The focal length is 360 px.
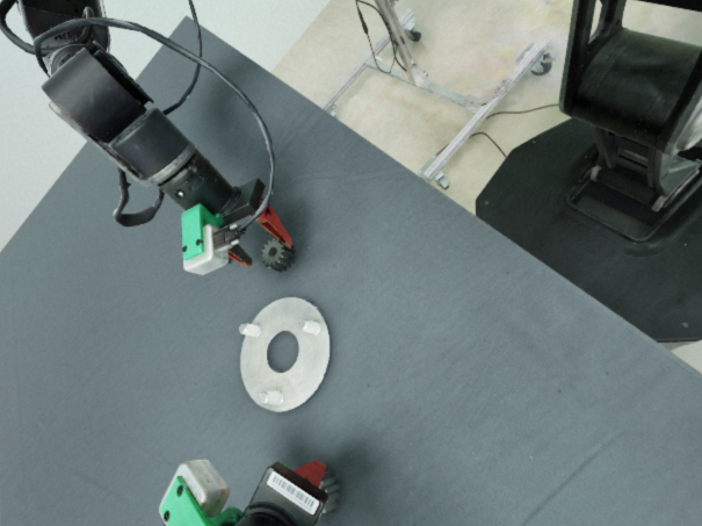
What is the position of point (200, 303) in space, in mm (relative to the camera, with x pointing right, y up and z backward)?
(-234, -63, -555)

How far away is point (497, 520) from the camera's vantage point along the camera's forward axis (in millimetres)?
295

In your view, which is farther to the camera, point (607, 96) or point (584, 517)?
point (607, 96)

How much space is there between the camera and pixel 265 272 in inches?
20.09

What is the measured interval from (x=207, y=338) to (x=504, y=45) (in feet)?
5.488

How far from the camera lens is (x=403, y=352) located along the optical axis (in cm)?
37.7

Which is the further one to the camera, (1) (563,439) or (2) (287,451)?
(2) (287,451)

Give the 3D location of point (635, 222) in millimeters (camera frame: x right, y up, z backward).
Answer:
(656, 94, -815)

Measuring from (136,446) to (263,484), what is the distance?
0.369 metres

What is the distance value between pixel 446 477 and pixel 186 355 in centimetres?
39.6

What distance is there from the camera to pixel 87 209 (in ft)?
2.800

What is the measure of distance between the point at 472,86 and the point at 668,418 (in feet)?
5.105

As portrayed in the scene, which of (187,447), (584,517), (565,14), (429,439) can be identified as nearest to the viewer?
(584,517)

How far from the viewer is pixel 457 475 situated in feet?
1.045

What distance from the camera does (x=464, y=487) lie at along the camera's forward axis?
0.313m

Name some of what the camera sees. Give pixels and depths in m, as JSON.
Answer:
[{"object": "silver carrier plate", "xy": [262, 372], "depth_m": 0.447}, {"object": "steel gear", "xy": [275, 254], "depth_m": 0.476}]

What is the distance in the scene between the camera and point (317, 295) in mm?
454

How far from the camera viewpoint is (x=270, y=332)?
46.0 centimetres
